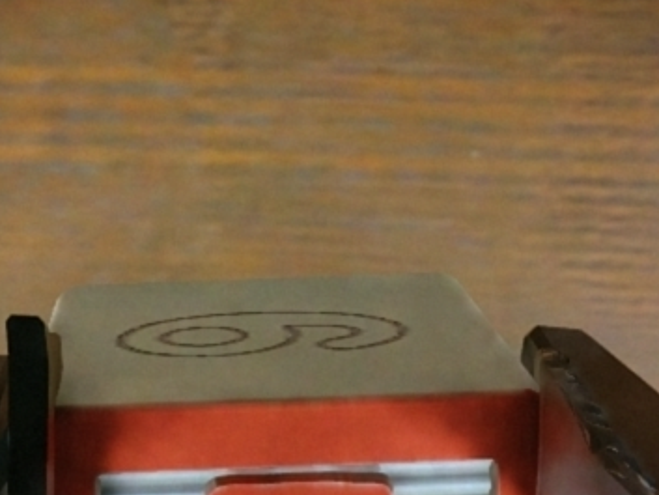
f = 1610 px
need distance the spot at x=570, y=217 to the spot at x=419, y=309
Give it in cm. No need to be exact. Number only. 7
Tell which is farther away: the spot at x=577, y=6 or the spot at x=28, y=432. spot at x=577, y=6
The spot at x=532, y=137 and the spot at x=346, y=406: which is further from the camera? spot at x=532, y=137
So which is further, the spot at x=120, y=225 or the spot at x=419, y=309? spot at x=120, y=225
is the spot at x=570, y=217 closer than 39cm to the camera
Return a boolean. true
